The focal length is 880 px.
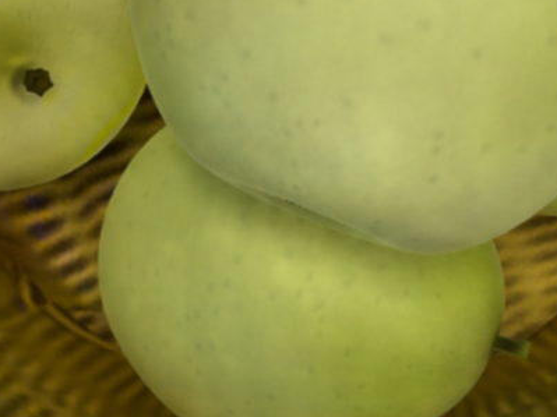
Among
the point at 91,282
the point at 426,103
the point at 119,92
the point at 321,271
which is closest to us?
the point at 426,103

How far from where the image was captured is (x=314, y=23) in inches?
3.70

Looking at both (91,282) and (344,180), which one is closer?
(344,180)

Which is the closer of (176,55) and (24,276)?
(176,55)

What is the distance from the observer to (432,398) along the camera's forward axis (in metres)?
0.16

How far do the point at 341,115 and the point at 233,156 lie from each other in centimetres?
1.7

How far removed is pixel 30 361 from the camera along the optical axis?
20.0cm

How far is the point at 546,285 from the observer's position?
8.66 inches

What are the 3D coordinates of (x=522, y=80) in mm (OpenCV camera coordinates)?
(27, -14, 97)

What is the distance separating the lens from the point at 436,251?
120mm

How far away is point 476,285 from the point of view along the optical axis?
0.16 m

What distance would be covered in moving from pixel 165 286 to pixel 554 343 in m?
0.10

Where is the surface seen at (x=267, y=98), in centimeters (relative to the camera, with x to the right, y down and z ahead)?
(-0.1, -1.3, 10.0)

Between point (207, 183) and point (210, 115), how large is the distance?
0.05m

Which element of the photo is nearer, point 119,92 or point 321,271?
point 321,271

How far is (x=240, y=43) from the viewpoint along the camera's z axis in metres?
0.10

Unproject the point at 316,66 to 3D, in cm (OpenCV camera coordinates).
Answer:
(0.4, -1.5, 9.6)

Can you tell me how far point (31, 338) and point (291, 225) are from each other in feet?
0.29

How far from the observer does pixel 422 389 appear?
0.16 meters

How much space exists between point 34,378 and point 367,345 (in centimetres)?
8.3

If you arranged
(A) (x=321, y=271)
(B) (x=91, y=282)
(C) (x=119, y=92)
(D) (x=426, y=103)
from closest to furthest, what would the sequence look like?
(D) (x=426, y=103)
(A) (x=321, y=271)
(C) (x=119, y=92)
(B) (x=91, y=282)

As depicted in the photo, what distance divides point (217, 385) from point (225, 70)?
0.245 feet

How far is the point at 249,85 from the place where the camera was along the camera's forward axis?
100 millimetres
